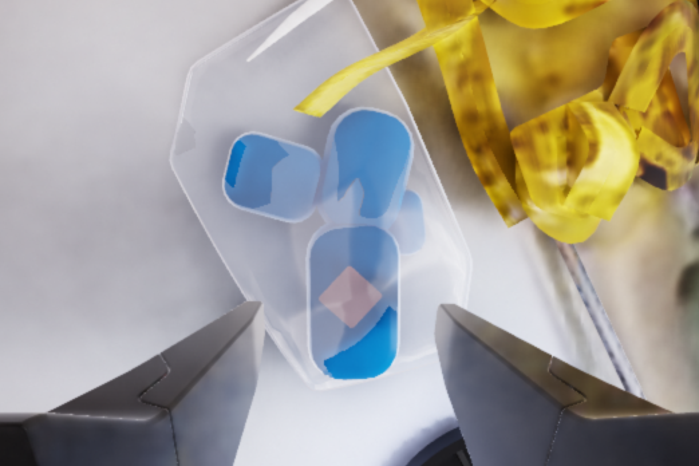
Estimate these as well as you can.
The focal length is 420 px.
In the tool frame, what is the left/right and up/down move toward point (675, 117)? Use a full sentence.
To point right at point (675, 117), I need to shift 100 mm to the right and 49 mm up.
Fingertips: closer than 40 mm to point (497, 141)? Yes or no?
No.
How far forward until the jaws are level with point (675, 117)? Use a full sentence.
The approach-axis offset between the TCP and point (675, 117) is 33 mm.
